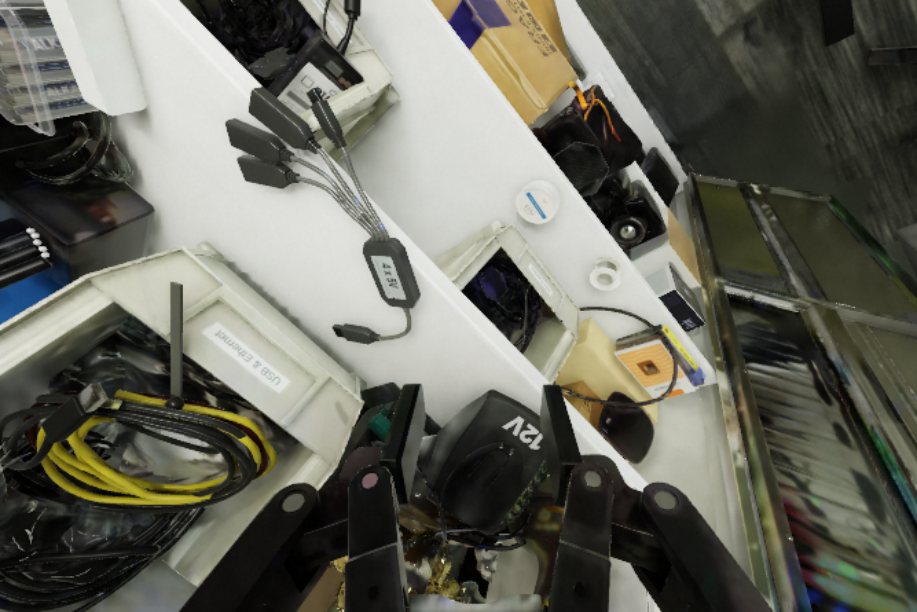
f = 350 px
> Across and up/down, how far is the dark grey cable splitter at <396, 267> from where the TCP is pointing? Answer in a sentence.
Correction is 6.0 cm to the left and 1.4 cm up.
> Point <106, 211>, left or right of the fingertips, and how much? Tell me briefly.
Just about 30.3 cm to the left.
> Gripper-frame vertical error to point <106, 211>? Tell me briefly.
Looks like 3.6 cm up.
